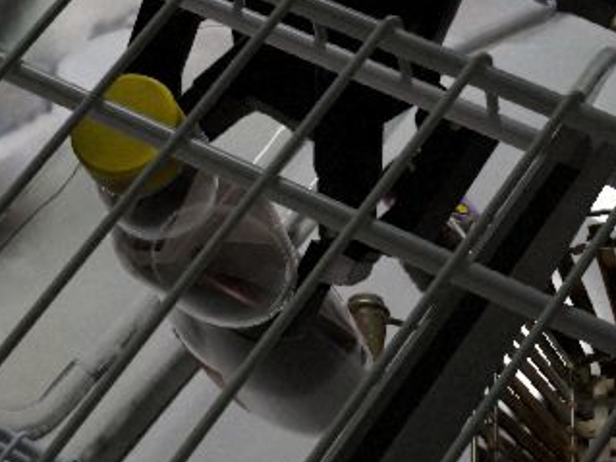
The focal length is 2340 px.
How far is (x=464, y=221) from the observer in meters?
1.336

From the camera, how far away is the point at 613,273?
4.185ft

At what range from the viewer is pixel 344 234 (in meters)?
0.524

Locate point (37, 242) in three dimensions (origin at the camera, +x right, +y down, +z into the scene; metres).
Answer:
(-0.161, 0.007, 1.402)

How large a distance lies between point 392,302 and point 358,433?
854 mm

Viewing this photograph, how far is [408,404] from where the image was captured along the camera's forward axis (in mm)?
514

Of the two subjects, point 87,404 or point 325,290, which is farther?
point 325,290

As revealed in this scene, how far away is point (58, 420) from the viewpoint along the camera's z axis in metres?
1.334

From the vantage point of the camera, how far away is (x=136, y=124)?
21.83 inches

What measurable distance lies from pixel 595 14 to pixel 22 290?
1405mm

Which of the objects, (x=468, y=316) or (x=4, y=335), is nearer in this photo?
(x=468, y=316)

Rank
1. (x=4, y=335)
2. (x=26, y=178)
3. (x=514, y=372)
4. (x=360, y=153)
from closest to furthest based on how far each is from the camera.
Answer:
1. (x=514, y=372)
2. (x=26, y=178)
3. (x=360, y=153)
4. (x=4, y=335)

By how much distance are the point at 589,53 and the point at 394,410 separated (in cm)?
102.8

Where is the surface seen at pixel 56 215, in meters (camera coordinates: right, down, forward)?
(-0.151, -0.009, 1.412)

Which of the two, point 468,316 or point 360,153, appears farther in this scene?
point 360,153

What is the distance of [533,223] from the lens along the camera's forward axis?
1.771 feet

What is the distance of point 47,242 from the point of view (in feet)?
4.597

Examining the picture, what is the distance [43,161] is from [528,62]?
37.95 inches

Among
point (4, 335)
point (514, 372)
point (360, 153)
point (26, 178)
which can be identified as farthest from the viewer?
point (4, 335)

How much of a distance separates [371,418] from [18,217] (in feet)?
3.039

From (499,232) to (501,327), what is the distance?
0.074 ft

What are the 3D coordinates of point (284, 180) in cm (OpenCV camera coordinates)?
(-0.5, -1.2, 53.9)

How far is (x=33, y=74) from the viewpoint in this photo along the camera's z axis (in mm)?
568
